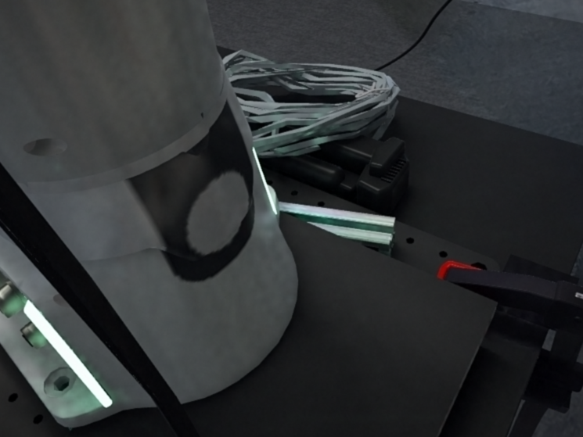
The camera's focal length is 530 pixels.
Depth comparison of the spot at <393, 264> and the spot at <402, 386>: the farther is the spot at <393, 264>.
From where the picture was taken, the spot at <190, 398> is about 27.8 centimetres away.
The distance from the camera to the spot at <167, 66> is 17.9 centimetres.
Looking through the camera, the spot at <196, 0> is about 18.6 centimetres away.
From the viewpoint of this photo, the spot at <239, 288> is 26.0 centimetres away.
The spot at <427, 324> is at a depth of 29.4 centimetres.
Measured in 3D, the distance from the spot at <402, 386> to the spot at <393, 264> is 7.8 centimetres.
